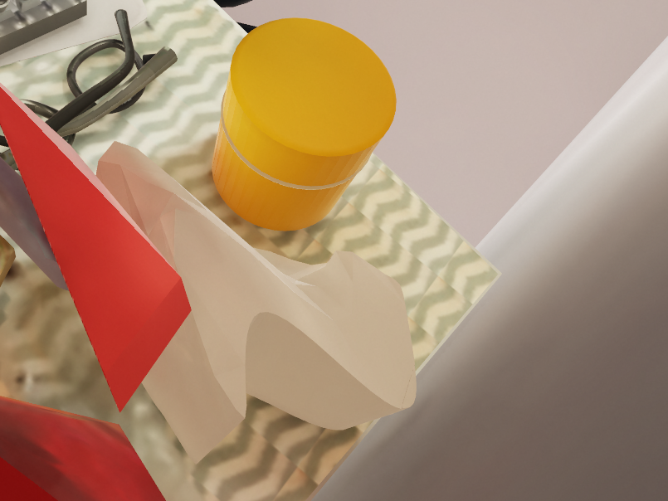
<question>What's the depth to the orange jar at (234, 180)?</question>
<answer>447 millimetres.</answer>
<question>At what distance from the camera does the spot at (168, 202) appear?</question>
<answer>Depth: 305 millimetres.</answer>
<question>For this photo, is the spot at (95, 47) or the spot at (335, 81) closer to the camera?</question>
<answer>The spot at (335, 81) is nearer.</answer>
<question>What's the distance from my viewpoint to the spot at (306, 187)?</question>
<answer>It's about 423 millimetres away.</answer>
<question>How far into the scene is the spot at (310, 126), counting from the camera?</question>
<answer>Depth: 394 millimetres.</answer>
<question>Depth to the spot at (378, 386), please.</question>
<answer>About 363 millimetres from the camera.</answer>
